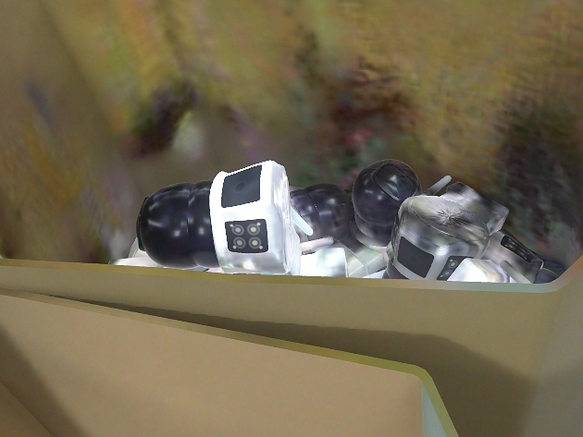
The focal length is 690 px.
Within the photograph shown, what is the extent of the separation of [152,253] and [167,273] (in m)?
0.29

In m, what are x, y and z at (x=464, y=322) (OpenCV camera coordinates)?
(0.089, 0.054, 0.358)

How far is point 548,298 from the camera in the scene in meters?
0.33

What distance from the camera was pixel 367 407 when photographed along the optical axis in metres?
0.38

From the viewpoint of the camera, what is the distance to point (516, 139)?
76.1 cm

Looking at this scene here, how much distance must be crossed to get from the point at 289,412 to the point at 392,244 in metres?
0.39

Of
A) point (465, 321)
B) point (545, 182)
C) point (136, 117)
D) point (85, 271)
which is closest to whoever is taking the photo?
point (465, 321)

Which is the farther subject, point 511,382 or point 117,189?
point 117,189

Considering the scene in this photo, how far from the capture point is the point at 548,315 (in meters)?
0.34

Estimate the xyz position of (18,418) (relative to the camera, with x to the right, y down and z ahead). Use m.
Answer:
(-0.228, 0.167, 0.581)

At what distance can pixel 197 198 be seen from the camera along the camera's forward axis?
2.094 ft

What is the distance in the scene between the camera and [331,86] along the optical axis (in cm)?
83.2

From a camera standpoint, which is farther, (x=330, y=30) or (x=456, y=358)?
(x=330, y=30)

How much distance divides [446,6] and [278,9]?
0.619 feet

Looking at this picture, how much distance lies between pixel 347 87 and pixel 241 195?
0.887 ft

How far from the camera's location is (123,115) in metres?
0.85

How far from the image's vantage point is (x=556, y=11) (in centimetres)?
62.8

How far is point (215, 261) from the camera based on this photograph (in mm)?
650

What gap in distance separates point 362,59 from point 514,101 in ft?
0.57

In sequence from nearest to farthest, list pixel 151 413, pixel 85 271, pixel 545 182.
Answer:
pixel 85 271 → pixel 151 413 → pixel 545 182

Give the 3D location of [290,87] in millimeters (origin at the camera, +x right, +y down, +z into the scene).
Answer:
(-2, -161, 851)

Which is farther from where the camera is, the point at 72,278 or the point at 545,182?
the point at 545,182

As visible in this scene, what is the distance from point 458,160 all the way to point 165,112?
14.58 inches
